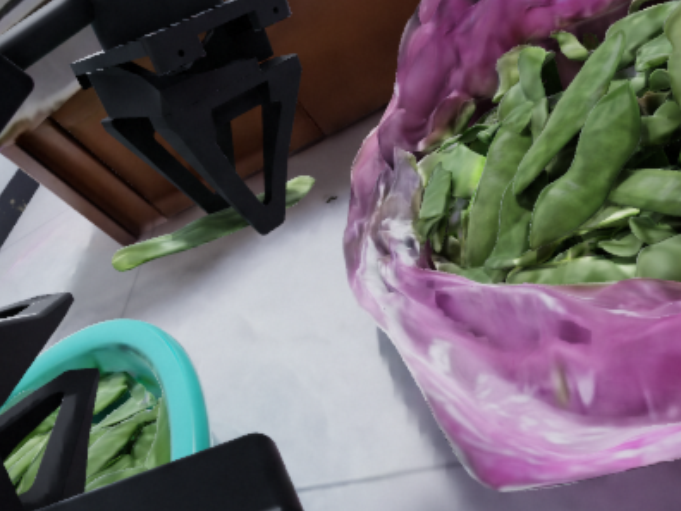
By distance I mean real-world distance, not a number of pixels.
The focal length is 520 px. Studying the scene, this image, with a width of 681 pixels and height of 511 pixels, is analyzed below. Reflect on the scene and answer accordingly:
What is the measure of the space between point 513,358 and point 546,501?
9.5 centimetres

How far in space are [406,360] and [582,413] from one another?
9.4 centimetres

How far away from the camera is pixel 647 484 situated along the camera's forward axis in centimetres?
32.8

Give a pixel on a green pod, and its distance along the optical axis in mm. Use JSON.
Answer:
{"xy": [212, 224], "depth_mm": 248}

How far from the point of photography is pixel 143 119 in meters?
0.24

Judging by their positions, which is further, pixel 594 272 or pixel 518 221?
pixel 518 221

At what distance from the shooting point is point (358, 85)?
2.307 feet

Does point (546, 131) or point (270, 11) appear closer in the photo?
point (270, 11)

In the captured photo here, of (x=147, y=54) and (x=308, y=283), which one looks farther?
(x=308, y=283)

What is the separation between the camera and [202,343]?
0.64 meters

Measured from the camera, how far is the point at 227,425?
1.753 feet

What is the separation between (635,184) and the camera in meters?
0.32

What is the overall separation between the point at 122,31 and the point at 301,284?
427 millimetres

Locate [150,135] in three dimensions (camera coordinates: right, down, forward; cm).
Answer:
(-9.5, -6.0, 24.8)

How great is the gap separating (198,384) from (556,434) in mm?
213

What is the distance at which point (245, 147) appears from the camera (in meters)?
0.79

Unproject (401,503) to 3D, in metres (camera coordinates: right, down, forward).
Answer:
(0.042, 0.180, 0.395)

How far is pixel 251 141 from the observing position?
2.561 feet
